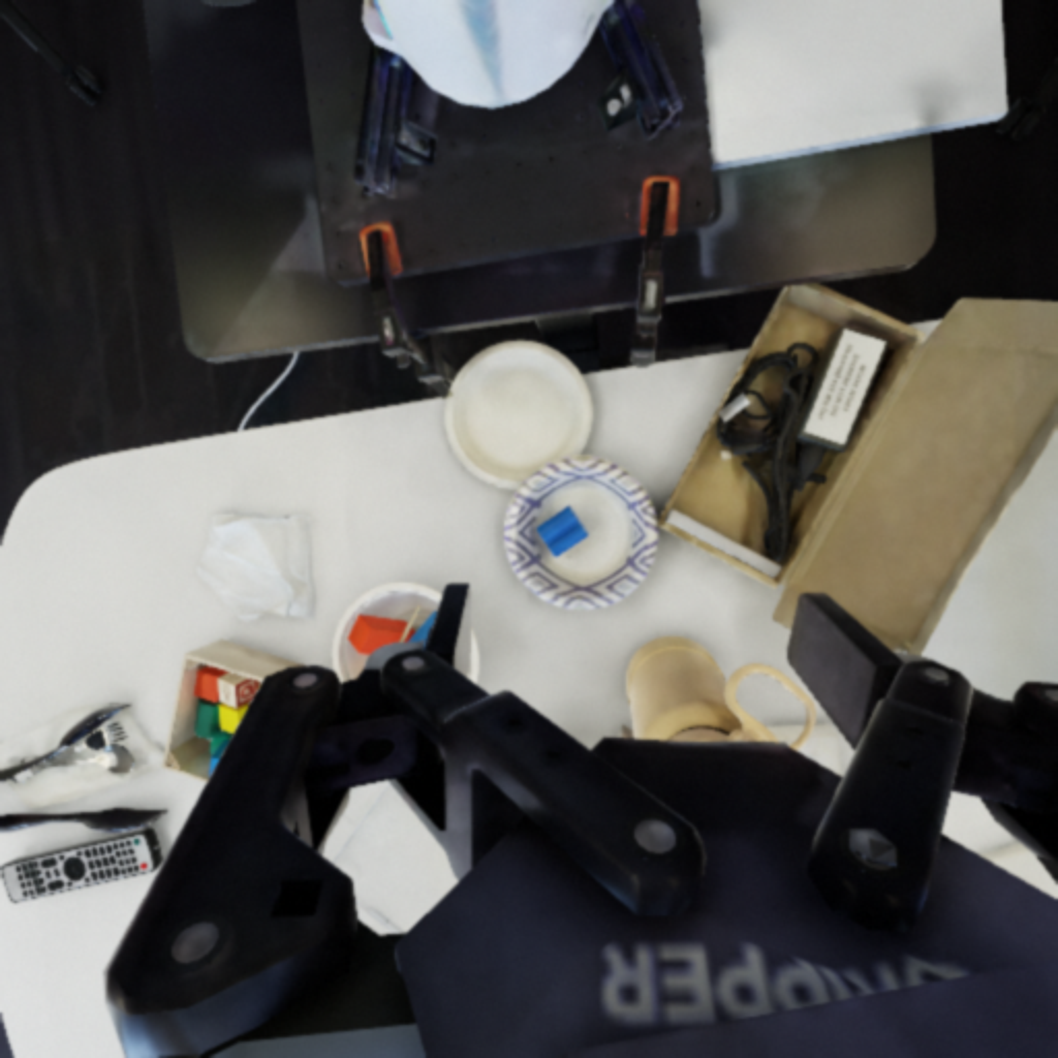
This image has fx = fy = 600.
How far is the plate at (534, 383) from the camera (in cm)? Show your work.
True span ≈ 15.0 cm
Edge pixels: (452, 446), (581, 374)
Apparent span = √((581 - 452)² + (446 - 374)²) = 148 px
Distance = focal length × true span / apparent span = 600 × 15.0 / 148 = 60.8 cm
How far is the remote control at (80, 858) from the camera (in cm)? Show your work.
True span ≈ 5.2 cm
Edge pixels: (77, 843), (87, 886)
Apparent span = √((87 - 77)² + (886 - 843)²) = 44 px
Distance = focal length × true span / apparent span = 600 × 5.2 / 44 = 70.9 cm
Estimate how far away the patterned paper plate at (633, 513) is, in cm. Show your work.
True span ≈ 15.1 cm
Edge pixels: (526, 479), (636, 588)
Apparent span = √((636 - 526)² + (588 - 479)²) = 155 px
Distance = focal length × true span / apparent span = 600 × 15.1 / 155 = 58.5 cm
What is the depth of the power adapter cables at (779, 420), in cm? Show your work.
True span ≈ 11.3 cm
Edge pixels: (731, 393), (836, 452)
Apparent span = √((836 - 731)² + (452 - 393)²) = 120 px
Distance = focal length × true span / apparent span = 600 × 11.3 / 120 = 56.5 cm
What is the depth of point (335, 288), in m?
0.495
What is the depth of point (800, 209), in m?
0.440
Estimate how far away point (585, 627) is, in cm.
62.9
